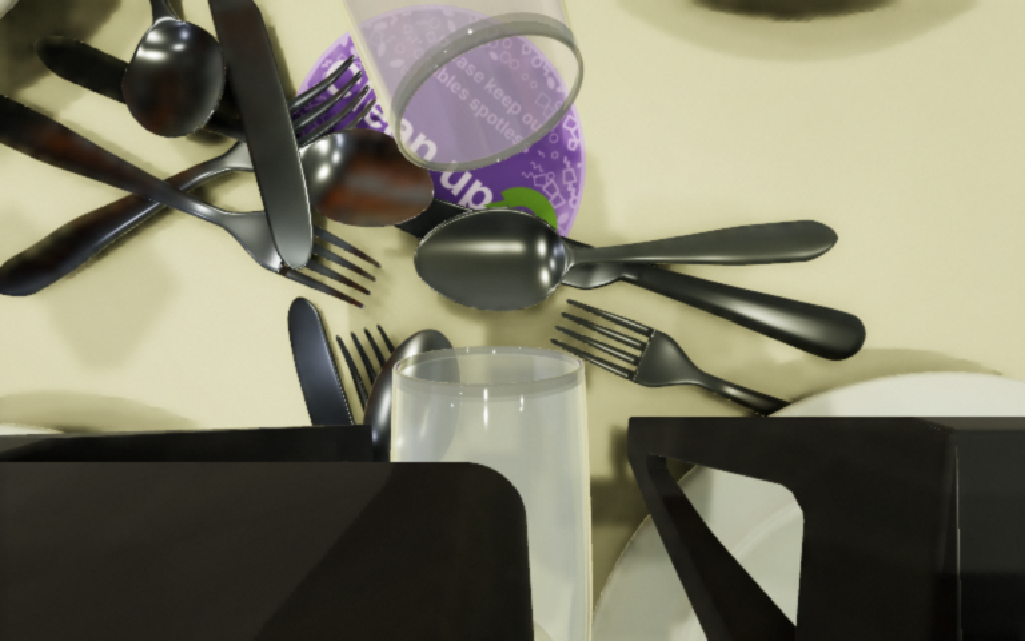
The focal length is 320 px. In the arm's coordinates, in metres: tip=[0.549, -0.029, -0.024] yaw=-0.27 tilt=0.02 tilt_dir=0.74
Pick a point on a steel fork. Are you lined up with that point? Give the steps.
Steel fork: at (663, 358)
Where the gripper would land: (501, 409)
Gap right in the picture: about 0.071 m
Gap up in the picture: about 0.023 m
Picture right, in the arm's axes = (cos(yaw), sin(yaw)) = (cos(-0.27), sin(-0.27)) = (0.964, -0.267)
Picture up, in the arm's axes = (-sin(yaw), cos(yaw)) = (0.267, 0.964)
Move = gap right * picture right + gap up * picture up = 0.071 * (0.964, -0.267) + 0.023 * (0.267, 0.964) = (0.075, 0.003) m
Target = tip + move = (0.549, -0.029) + (0.075, 0.003) = (0.624, -0.026) m
Distance to move = sqrt(0.075^2 + 0.003^2) = 0.075 m
Lined up (within 0.02 m)? 0.075 >= 0.02, so no
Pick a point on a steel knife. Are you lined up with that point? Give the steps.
Steel knife: at (278, 182)
Where the gripper would land: (501, 409)
Gap right in the picture: about -0.087 m
Gap up in the picture: about 0.093 m
Picture right, in the arm's axes = (cos(yaw), sin(yaw)) = (cos(-0.27), sin(-0.27)) = (0.964, -0.267)
Picture up, in the arm's axes = (-sin(yaw), cos(yaw)) = (0.267, 0.964)
Move = gap right * picture right + gap up * picture up = -0.087 * (0.964, -0.267) + 0.093 * (0.267, 0.964) = (-0.059, 0.113) m
Target = tip + move = (0.549, -0.029) + (-0.059, 0.113) = (0.490, 0.084) m
Distance to move = sqrt((-0.059)^2 + 0.113^2) = 0.127 m
Lined up (within 0.02 m)? 0.127 >= 0.02, so no
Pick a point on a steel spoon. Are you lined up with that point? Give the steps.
Steel spoon: at (166, 56)
Where the gripper would land: (501, 409)
Gap right in the picture: about -0.134 m
Gap up in the picture: about 0.144 m
Picture right, in the arm's axes = (cos(yaw), sin(yaw)) = (cos(-0.27), sin(-0.27)) = (0.964, -0.267)
Picture up, in the arm's axes = (-sin(yaw), cos(yaw)) = (0.267, 0.964)
Move = gap right * picture right + gap up * picture up = -0.134 * (0.964, -0.267) + 0.144 * (0.267, 0.964) = (-0.091, 0.175) m
Target = tip + move = (0.549, -0.029) + (-0.091, 0.175) = (0.458, 0.146) m
Distance to move = sqrt((-0.091)^2 + 0.175^2) = 0.197 m
Lined up (within 0.02 m)? 0.197 >= 0.02, so no
